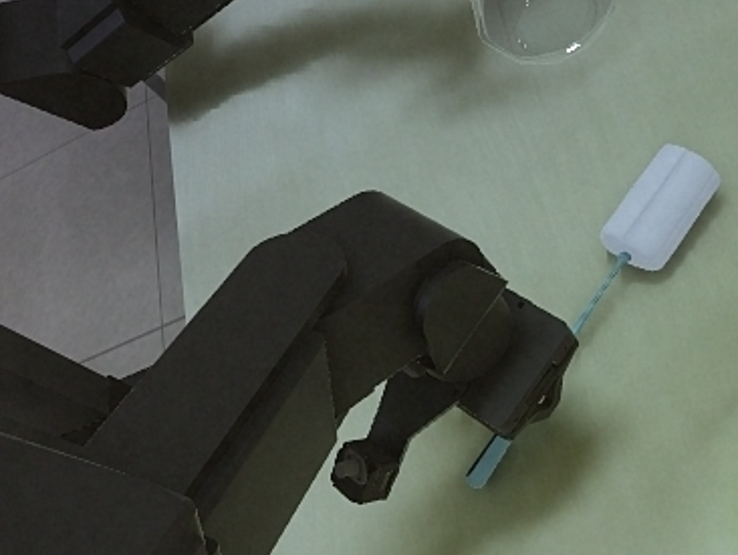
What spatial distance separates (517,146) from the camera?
2.353 ft

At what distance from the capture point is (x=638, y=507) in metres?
0.563

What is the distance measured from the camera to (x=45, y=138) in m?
2.283

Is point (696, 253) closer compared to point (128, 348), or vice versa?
point (696, 253)

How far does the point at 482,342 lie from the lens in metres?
0.468

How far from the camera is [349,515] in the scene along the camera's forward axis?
649mm

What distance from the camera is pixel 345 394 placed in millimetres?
407

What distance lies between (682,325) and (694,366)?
1.12 inches

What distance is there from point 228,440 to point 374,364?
104mm

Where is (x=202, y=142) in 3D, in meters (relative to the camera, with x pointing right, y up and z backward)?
(-0.154, 0.125, -0.883)

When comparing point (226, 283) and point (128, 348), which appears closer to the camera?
point (226, 283)

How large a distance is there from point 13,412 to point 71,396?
63 millimetres

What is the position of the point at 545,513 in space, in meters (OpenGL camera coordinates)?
(0.111, -0.148, -0.587)

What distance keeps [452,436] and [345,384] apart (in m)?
0.253

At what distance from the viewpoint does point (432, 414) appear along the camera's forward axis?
1.607 ft

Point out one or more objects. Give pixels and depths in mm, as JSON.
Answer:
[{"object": "sponge cup brush", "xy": [672, 204], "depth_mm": 587}]

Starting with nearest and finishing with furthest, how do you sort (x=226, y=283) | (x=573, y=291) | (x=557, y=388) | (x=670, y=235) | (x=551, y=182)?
(x=226, y=283), (x=557, y=388), (x=670, y=235), (x=573, y=291), (x=551, y=182)

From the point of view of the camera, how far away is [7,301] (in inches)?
82.37
